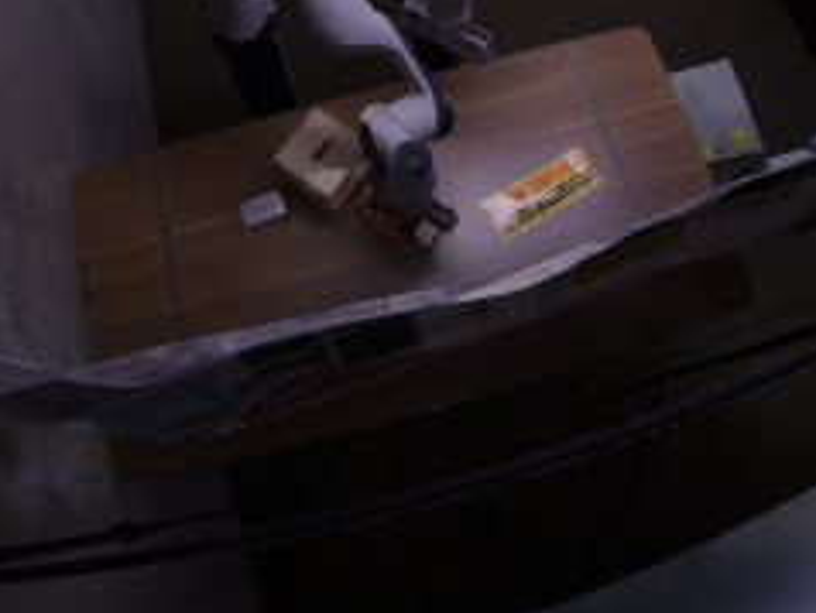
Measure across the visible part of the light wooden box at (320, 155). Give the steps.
True span: about 19.1 cm
Edge pixels: (292, 134), (359, 184)
Span in pixels = sqrt((359 - 292)^2 + (184 - 134)^2) = 84 px
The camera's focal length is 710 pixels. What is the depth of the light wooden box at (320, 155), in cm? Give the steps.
Distance = focal length * true span / span in pixels = 710 * 19.1 / 84 = 161.4 cm
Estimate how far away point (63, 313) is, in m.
1.45
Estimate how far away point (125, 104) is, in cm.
232.0
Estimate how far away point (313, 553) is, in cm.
211.9
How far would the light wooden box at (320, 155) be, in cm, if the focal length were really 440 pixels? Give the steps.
Distance = focal length * true span / span in pixels = 440 * 19.1 / 84 = 100.0 cm
